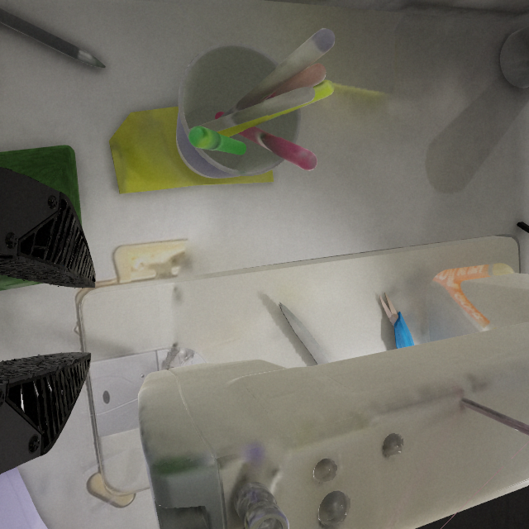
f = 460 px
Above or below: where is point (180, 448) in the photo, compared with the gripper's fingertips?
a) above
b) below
b)
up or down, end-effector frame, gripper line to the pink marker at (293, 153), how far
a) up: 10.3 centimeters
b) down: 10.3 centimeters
a)
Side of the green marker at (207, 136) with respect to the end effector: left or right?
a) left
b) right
b)
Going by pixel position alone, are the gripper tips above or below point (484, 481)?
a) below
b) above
b)
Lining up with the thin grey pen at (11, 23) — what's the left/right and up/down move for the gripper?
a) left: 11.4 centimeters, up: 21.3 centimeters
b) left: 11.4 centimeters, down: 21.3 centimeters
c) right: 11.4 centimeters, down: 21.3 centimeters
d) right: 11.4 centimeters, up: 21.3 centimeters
a)
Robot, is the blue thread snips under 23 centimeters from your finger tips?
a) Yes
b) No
b)
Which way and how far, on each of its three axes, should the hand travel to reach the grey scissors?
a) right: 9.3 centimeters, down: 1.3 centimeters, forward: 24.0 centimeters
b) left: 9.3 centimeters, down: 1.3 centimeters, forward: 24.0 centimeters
a)
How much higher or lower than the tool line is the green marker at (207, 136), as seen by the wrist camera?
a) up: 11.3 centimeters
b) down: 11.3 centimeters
a)
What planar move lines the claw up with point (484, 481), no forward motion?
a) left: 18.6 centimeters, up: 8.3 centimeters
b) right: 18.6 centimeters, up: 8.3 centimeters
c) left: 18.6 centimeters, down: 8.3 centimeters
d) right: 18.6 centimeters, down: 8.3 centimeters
d)
